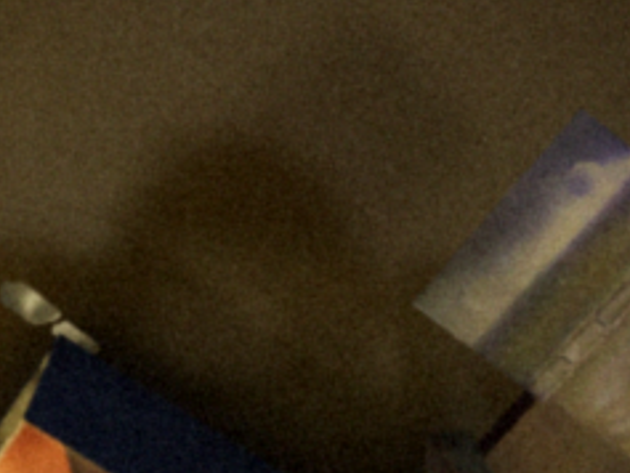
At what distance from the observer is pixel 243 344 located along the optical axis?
201mm

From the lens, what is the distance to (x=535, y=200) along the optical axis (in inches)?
7.82

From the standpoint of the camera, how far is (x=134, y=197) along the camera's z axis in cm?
19.3

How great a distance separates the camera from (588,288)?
0.667 feet

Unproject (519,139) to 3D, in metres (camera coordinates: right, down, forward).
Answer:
(0.034, -0.017, 0.196)

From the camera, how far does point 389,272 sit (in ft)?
0.656

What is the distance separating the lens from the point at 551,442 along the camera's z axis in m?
0.211

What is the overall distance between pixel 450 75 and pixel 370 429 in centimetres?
6.5

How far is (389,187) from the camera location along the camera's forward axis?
0.196 metres

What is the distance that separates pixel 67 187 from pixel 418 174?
2.39 inches

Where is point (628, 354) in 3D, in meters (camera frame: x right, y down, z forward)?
(0.054, 0.020, 0.208)

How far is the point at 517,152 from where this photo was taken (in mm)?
197

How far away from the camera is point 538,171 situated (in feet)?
0.648

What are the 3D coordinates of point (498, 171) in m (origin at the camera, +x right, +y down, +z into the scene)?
(0.031, -0.011, 0.197)

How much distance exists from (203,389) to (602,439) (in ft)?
0.237
